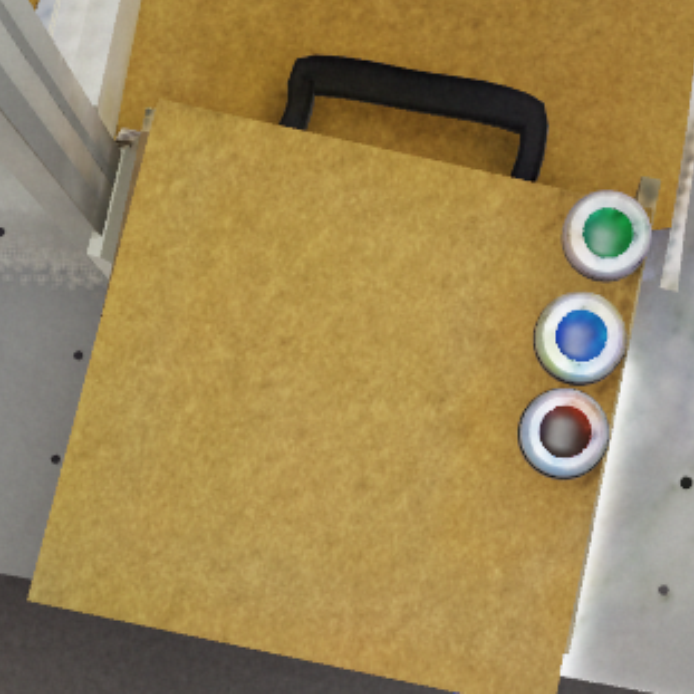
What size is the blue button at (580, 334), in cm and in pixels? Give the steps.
Real size ≈ 7.2 cm
Endpoints: (580, 292), (580, 385)
Apparent size = 385 - 292 = 93 px
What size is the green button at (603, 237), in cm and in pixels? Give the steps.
Real size ≈ 7.2 cm
Endpoints: (573, 268), (639, 203)
Apparent size = sqrt((639 - 573)^2 + (268 - 203)^2) = 93 px
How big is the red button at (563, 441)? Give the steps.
Real size ≈ 7.0 cm
Endpoints: (563, 388), (563, 479)
Apparent size = 479 - 388 = 91 px
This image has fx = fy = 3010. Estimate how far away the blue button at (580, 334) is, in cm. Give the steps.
Depth = focal length * real size / apparent size = 3010 * 7.2 / 93 = 233.0 cm
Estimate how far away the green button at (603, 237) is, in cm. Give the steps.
Depth = focal length * real size / apparent size = 3010 * 7.2 / 93 = 233.0 cm
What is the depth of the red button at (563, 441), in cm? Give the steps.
Depth = focal length * real size / apparent size = 3010 * 7.0 / 91 = 231.5 cm
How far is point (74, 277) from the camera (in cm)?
279.5
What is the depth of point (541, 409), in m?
2.33
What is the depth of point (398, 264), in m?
2.38
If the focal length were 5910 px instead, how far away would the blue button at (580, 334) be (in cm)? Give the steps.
Depth = focal length * real size / apparent size = 5910 * 7.2 / 93 = 457.5 cm
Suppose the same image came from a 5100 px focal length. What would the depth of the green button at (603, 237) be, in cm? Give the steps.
Depth = focal length * real size / apparent size = 5100 * 7.2 / 93 = 394.8 cm
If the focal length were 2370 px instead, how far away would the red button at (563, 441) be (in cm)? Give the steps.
Depth = focal length * real size / apparent size = 2370 * 7.0 / 91 = 182.3 cm
